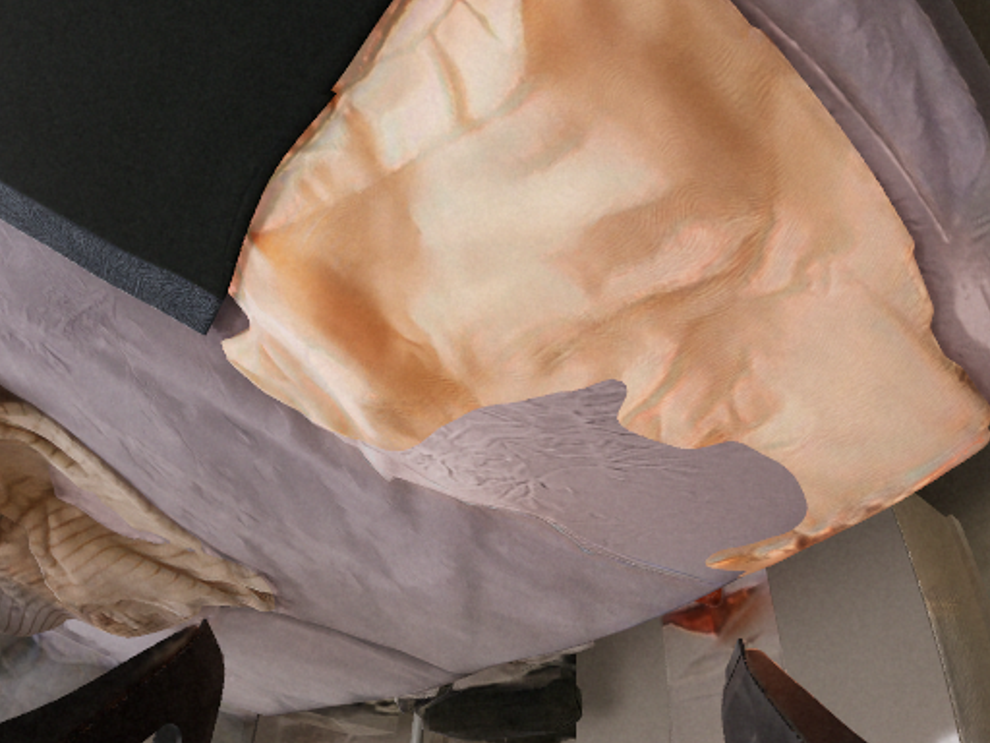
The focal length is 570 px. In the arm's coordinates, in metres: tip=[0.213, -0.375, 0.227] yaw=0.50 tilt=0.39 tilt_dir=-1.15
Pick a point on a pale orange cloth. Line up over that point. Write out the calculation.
Pale orange cloth: pixel (706, 252)
Spot straight below the gripper: (511, 165)
Gap right in the image ≈ 0.092 m
Gap up in the image ≈ -0.041 m
Image right, in the arm's axes = (cos(yaw), sin(yaw)) = (cos(0.50), sin(0.50)) = (0.878, 0.479)
Image up, in the arm's axes = (-sin(yaw), cos(yaw)) = (-0.479, 0.878)
Move = gap right × image right + gap up × image up = 0.092 × (0.878, 0.479) + (-0.041) × (-0.479, 0.878) = (0.100, 0.008) m
New position = tip + move = (0.213, -0.375) + (0.100, 0.008) = (0.313, -0.367) m
Distance to move = √(0.100² + 0.008²) = 0.100 m
Already lined up (within 0.02 m)? 0.100 ≥ 0.02, so no
